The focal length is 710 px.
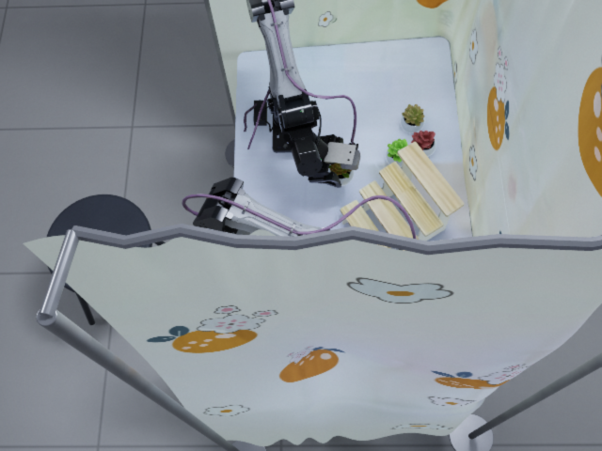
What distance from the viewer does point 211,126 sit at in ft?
9.06

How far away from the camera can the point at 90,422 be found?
2.34 meters

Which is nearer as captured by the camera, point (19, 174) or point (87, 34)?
point (19, 174)

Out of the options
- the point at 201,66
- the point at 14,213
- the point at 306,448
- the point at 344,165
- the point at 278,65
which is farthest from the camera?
the point at 201,66

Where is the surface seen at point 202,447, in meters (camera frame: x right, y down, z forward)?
(-0.320, 0.724, 2.295)

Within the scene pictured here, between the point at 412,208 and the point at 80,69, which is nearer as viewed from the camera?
the point at 412,208

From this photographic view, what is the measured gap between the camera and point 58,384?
7.847 ft

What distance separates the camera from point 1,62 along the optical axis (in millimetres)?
2916

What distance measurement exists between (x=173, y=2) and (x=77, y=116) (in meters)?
0.65

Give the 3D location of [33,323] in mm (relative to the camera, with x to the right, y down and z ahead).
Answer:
(-940, 345, 2478)

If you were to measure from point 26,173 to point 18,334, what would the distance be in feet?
2.08

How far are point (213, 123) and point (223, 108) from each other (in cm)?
7.6

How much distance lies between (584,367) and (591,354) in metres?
1.24

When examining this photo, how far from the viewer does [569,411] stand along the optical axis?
2.30 metres

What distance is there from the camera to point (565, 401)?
230.9 cm

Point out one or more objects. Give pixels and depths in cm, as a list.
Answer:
- wooden tiered display shelf (403, 184): 166.7 cm
- olive-yellow succulent (411, 116): 181.5 cm

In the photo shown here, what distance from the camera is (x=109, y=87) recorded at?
9.344 ft

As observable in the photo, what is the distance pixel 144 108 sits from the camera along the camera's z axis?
2.80m
